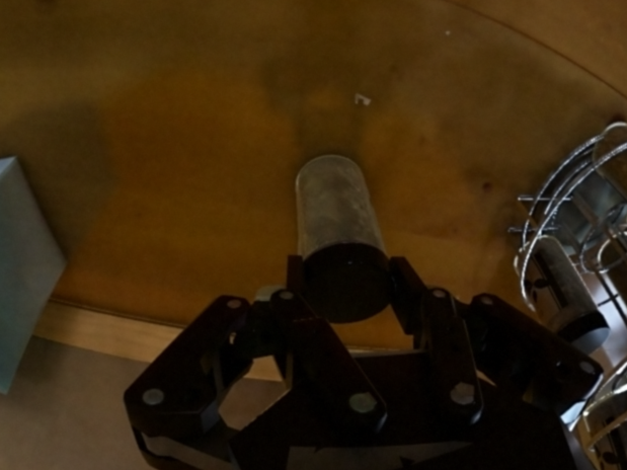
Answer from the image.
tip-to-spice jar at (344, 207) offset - 0.1 cm to the right, 2.9 cm up, 1.1 cm forward
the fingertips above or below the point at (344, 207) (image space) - below
